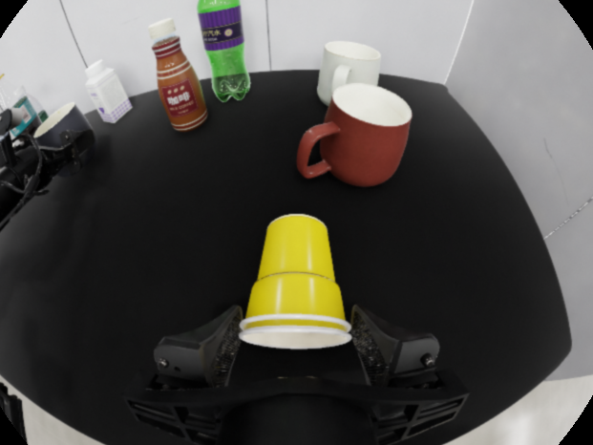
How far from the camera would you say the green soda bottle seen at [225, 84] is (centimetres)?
Approximately 31.1 centimetres

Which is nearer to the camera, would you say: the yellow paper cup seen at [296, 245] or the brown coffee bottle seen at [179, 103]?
The yellow paper cup

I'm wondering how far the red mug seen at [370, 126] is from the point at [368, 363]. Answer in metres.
Approximately 0.174 metres

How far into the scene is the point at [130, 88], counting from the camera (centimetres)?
Approximately 38.0 centimetres

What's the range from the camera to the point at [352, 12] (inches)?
Approximately 12.1 inches

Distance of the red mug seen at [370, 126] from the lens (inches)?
Approximately 7.1 inches

